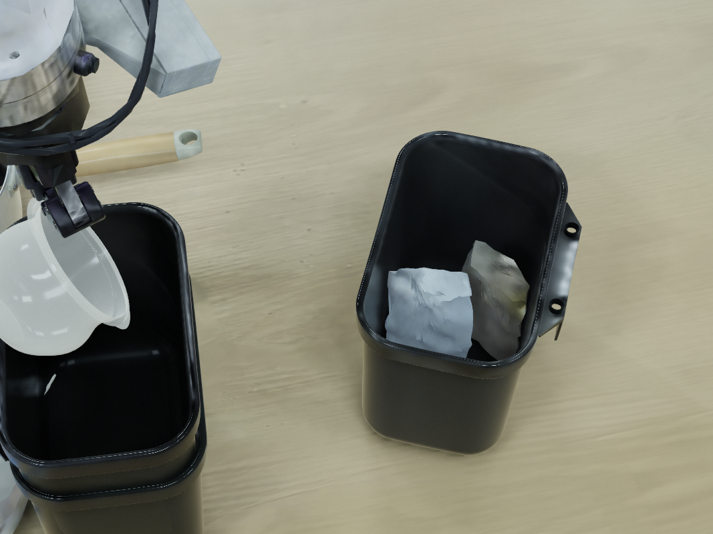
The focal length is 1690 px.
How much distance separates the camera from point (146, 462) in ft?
3.406

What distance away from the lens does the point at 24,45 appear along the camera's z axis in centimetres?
82.1

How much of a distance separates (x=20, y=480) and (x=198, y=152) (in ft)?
1.141

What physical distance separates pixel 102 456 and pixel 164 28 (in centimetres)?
28.2

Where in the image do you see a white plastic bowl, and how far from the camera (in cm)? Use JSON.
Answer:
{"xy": [17, 292], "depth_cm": 99.9}

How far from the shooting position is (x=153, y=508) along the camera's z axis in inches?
43.63

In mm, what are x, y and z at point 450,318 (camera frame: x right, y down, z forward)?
(70, 38, 1249)

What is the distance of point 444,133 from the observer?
123.7 cm

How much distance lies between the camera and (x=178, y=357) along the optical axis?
1245 millimetres

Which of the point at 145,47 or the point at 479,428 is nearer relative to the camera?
the point at 145,47

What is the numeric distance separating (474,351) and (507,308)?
0.282ft

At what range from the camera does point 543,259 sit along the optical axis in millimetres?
1241

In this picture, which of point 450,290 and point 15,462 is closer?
point 15,462

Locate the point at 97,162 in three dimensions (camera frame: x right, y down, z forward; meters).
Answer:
(-0.202, -0.082, 1.322)

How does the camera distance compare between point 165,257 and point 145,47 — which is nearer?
point 145,47

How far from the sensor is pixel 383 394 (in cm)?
120.7

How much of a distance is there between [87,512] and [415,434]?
266 mm

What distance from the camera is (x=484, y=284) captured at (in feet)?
4.115
